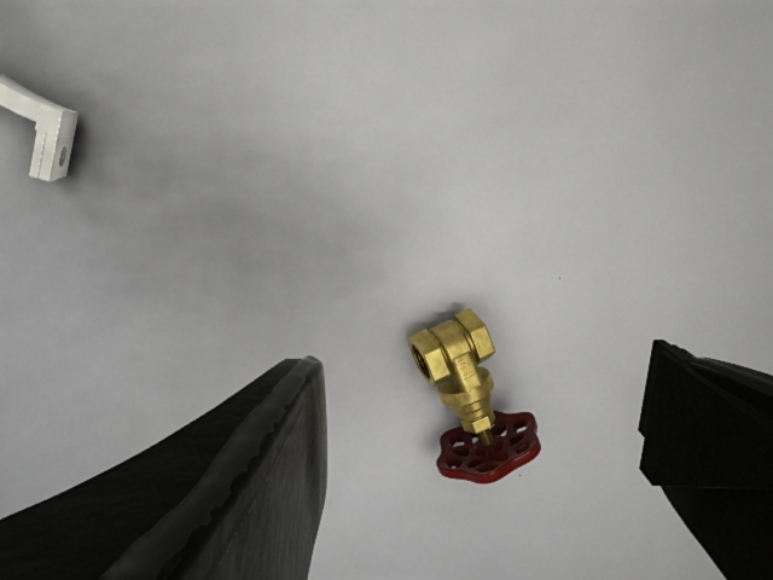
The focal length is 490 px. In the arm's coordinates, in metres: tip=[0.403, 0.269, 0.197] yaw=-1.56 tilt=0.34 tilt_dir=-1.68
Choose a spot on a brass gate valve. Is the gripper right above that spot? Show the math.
Brass gate valve: at (447, 361)
Going straight down, the gripper lands at: (321, 237)
Offset right in the picture ≈ 0.047 m
Offset up in the picture ≈ -0.055 m
Picture right, in the arm's axes = (cos(yaw), sin(yaw)) = (cos(-1.56), sin(-1.56)) = (0.011, -1.000)
Picture up, in the arm's axes = (-sin(yaw), cos(yaw)) = (1.000, 0.011)
Move = offset right × picture right + offset up × picture up = 0.047 × (0.011, -1.000) + (-0.055) × (1.000, 0.011) = (-0.054, -0.048) m
Goal = tip + move = (0.403, 0.269) + (-0.054, -0.048) = (0.349, 0.221) m
Distance to move = √((-0.054)² + (-0.048)²) = 0.072 m
Lined up (within 0.02 m)? 0.072 ≥ 0.02, so no
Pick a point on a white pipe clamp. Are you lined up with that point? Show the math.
White pipe clamp: at (52, 145)
Going straight down, the gripper lands at: (321, 237)
Offset right in the picture ≈ -0.084 m
Offset up in the picture ≈ 0.038 m
Picture right, in the arm's axes = (cos(yaw), sin(yaw)) = (cos(-1.56), sin(-1.56)) = (0.011, -1.000)
Picture up, in the arm's axes = (-sin(yaw), cos(yaw)) = (1.000, 0.011)
Move = offset right × picture right + offset up × picture up = -0.084 × (0.011, -1.000) + 0.038 × (1.000, 0.011) = (0.037, 0.084) m
Goal = tip + move = (0.403, 0.269) + (0.037, 0.084) = (0.440, 0.353) m
Distance to move = √(0.037² + 0.084²) = 0.092 m
Lined up (within 0.02 m)? 0.092 ≥ 0.02, so no
